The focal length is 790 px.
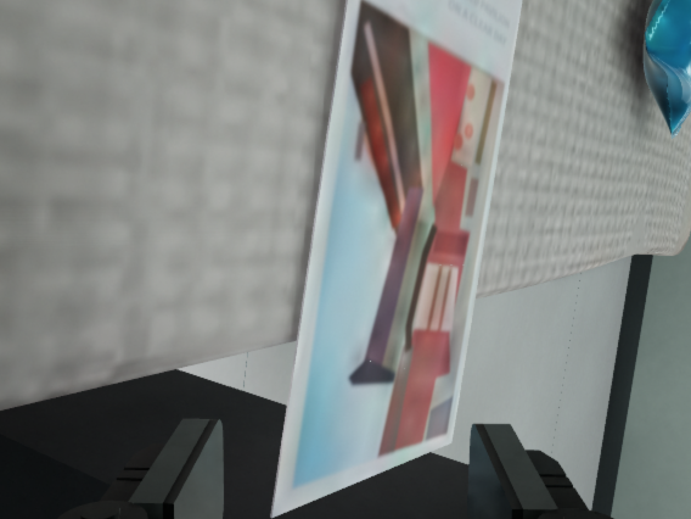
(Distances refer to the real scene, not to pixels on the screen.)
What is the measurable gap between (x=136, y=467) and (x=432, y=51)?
12.3cm

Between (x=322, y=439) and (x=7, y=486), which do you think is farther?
(x=7, y=486)

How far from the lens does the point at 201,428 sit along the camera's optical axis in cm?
14.0

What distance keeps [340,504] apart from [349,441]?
106 mm

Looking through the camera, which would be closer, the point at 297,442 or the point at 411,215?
the point at 297,442

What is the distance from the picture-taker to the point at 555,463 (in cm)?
13.6

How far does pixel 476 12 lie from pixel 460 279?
0.249ft

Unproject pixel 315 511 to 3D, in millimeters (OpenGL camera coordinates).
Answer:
(-11, -90, -282)

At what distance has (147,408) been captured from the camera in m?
0.374

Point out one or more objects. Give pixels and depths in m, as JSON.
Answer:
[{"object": "blue packet", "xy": [681, 55], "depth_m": 0.333}, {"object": "postcard", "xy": [371, 356], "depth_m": 0.198}]

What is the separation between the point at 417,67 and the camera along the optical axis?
7.61 inches

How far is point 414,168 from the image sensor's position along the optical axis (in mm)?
200

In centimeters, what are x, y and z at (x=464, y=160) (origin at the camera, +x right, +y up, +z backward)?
(3.4, 2.8, -22.4)

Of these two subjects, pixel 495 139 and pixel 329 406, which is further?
pixel 495 139

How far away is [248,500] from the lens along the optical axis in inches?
11.18

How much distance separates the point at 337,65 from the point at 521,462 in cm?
8.8

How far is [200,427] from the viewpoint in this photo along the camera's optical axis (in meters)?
0.141

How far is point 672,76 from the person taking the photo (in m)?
0.346
